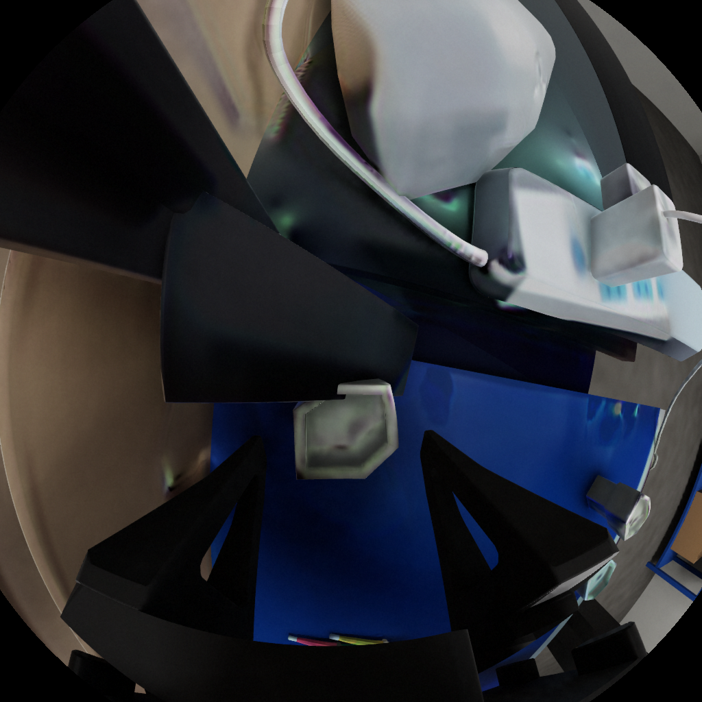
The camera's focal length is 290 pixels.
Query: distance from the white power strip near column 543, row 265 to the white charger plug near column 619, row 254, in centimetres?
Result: Roughly 4.9 centimetres.
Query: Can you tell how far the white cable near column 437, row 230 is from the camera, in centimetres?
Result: The white cable near column 437, row 230 sits about 14.3 centimetres away.
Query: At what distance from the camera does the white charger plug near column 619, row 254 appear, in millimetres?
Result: Depth: 105 millimetres.
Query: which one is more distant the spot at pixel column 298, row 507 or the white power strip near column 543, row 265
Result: That's the spot at pixel column 298, row 507.
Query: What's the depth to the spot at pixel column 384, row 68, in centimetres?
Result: Looks like 9.5 centimetres.
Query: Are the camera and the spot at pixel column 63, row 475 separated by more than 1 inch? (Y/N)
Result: Y
